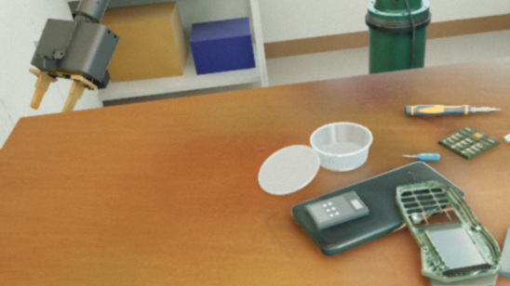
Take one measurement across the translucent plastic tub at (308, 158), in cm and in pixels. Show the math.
True size ~ 13.9 cm
Endpoints: (258, 177), (372, 134)
Apparent size = sqrt((372 - 258)**2 + (177 - 134)**2) = 122 px
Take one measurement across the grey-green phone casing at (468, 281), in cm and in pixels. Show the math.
True size ~ 5.6 cm
Endpoints: (429, 284), (496, 280)
Apparent size = sqrt((496 - 429)**2 + (284 - 280)**2) = 67 px
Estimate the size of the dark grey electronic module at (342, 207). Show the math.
True size ~ 5.4 cm
Endpoints: (310, 218), (361, 202)
Apparent size = sqrt((361 - 310)**2 + (218 - 202)**2) = 53 px
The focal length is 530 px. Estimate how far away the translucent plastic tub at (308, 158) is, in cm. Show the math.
Distance from the camera = focal length * true size / apparent size = 530 * 13.9 / 122 = 60.4 cm
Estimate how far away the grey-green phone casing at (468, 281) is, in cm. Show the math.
Distance from the camera = focal length * true size / apparent size = 530 * 5.6 / 67 = 44.3 cm
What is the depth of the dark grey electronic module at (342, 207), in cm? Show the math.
Distance from the camera = focal length * true size / apparent size = 530 * 5.4 / 53 = 54.0 cm
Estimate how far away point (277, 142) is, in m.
0.666
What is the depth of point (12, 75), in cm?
153.4
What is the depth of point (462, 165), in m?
0.596
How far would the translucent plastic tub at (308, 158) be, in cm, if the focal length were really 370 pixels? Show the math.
Distance from the camera = focal length * true size / apparent size = 370 * 13.9 / 122 = 42.2 cm
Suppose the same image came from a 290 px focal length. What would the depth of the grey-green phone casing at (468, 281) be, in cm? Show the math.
Distance from the camera = focal length * true size / apparent size = 290 * 5.6 / 67 = 24.2 cm
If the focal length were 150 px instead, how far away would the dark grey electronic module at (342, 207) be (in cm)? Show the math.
Distance from the camera = focal length * true size / apparent size = 150 * 5.4 / 53 = 15.3 cm
